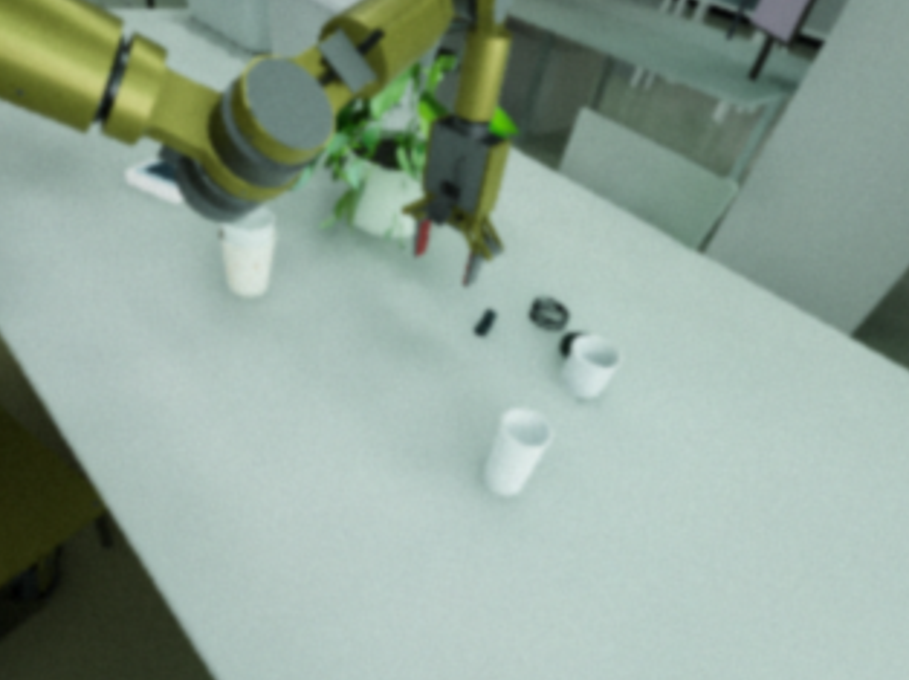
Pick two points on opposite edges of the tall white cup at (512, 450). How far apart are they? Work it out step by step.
Actual span ≈ 10.1 cm
Edges: (490, 488), (535, 412)
Span in the image = √((535 − 490)² + (488 − 412)²) = 88 px
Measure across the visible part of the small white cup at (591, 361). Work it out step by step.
Actual span ≈ 8.7 cm
Edges: (576, 393), (603, 339)
Span in the image = √((603 − 576)² + (393 − 339)²) = 60 px
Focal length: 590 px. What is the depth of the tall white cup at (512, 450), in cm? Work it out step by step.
Distance from the camera = focal length × actual span ÷ span in the image = 590 × 10.1 ÷ 88 = 67.7 cm
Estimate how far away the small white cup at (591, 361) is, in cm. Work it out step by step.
Distance from the camera = focal length × actual span ÷ span in the image = 590 × 8.7 ÷ 60 = 85.5 cm
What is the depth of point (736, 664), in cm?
56.8
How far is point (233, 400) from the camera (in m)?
0.699
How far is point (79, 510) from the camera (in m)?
1.058
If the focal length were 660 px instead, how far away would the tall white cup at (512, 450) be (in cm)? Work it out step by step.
Distance from the camera = focal length × actual span ÷ span in the image = 660 × 10.1 ÷ 88 = 75.8 cm
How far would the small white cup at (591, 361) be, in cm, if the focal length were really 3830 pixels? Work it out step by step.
Distance from the camera = focal length × actual span ÷ span in the image = 3830 × 8.7 ÷ 60 = 555.4 cm
